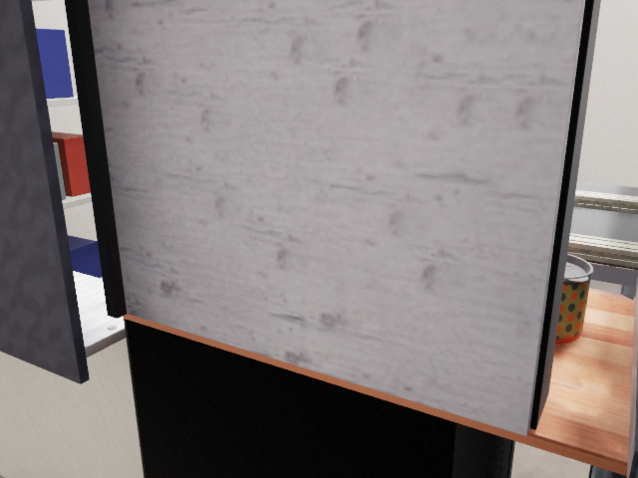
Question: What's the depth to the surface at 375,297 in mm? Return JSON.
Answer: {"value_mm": 376}

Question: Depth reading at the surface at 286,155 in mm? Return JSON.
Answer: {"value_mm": 382}

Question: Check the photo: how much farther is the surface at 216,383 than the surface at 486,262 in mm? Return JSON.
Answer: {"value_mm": 164}

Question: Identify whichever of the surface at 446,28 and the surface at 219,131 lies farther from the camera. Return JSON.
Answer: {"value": "surface at 219,131"}

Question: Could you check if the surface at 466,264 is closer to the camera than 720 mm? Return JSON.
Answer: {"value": true}

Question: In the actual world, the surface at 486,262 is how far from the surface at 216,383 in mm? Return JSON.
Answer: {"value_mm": 274}

